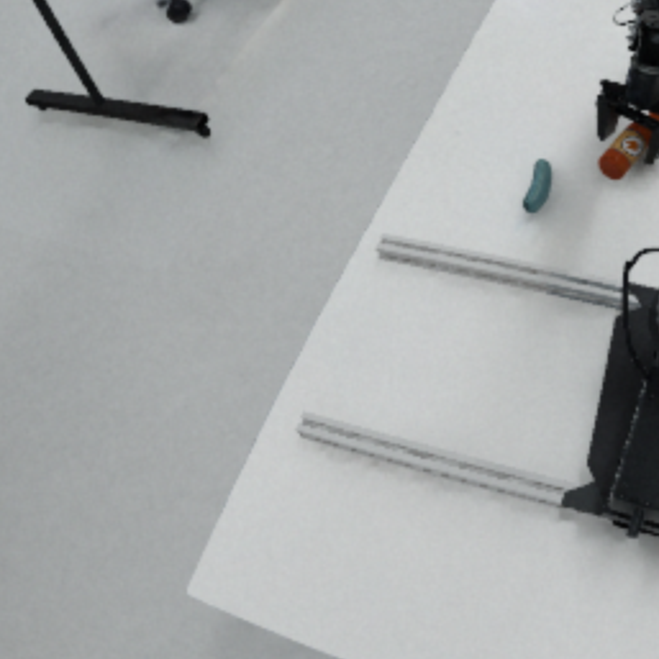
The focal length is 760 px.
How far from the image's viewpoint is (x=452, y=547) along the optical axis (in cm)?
62.5

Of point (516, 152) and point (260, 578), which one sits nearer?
point (260, 578)

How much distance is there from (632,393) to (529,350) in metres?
0.11

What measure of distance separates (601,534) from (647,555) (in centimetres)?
4.3

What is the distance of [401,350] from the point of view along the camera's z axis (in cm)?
73.5

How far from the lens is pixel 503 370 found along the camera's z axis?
0.69m

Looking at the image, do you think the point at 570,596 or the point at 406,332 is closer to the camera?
the point at 570,596

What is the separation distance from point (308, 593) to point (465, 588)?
13.7cm

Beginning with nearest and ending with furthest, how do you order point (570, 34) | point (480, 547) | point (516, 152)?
1. point (480, 547)
2. point (516, 152)
3. point (570, 34)

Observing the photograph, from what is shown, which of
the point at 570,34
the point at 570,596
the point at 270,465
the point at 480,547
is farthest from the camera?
the point at 570,34

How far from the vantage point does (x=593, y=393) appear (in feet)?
2.16

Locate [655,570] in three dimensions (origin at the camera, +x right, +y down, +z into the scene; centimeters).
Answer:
(26.4, 20.0, 56.5)

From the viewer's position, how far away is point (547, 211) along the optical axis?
2.538ft

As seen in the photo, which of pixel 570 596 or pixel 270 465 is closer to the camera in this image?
pixel 570 596

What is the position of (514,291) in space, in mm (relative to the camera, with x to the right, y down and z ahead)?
(181, -39, 735)

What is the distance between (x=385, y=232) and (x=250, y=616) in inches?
16.41

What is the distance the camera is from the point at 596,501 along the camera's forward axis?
0.59 metres

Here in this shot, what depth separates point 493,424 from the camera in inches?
26.41

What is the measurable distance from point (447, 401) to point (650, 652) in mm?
289

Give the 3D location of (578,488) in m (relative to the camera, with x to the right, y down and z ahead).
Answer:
(0.204, 0.132, 0.598)

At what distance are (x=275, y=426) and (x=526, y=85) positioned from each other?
507mm

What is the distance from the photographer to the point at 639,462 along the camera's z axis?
0.54 m

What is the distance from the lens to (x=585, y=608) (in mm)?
567
